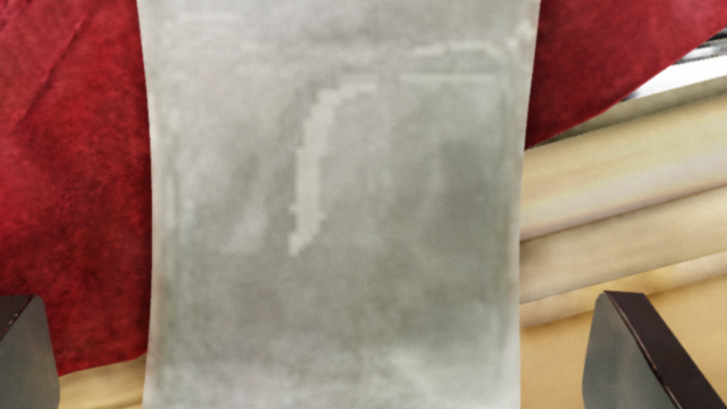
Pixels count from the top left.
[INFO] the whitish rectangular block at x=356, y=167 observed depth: 118 mm.
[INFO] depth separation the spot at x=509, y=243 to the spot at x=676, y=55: 21 mm.
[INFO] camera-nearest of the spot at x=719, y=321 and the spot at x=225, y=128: The spot at x=225, y=128.
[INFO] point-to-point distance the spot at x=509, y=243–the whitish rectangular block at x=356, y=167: 30 mm.
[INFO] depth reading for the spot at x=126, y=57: 130 mm.
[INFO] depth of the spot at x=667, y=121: 179 mm.
